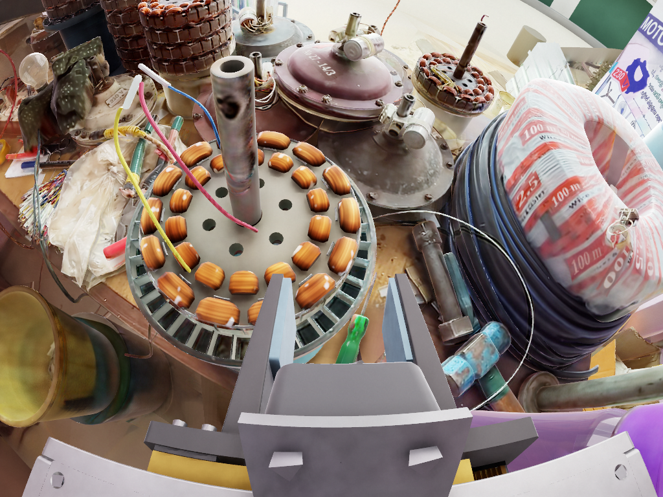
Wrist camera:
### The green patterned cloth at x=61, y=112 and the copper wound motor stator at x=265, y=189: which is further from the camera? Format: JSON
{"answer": "green patterned cloth"}

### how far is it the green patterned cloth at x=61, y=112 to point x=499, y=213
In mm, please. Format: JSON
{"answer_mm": 572}

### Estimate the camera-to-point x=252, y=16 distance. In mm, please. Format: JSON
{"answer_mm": 417}

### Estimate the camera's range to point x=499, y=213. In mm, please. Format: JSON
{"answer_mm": 323}

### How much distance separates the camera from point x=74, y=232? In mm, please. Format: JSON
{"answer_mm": 294}

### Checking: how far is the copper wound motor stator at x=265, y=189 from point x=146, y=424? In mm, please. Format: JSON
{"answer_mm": 1071}

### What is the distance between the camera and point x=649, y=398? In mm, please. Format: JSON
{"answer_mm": 162}

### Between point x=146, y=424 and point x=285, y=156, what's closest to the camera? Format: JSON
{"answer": "point x=285, y=156"}

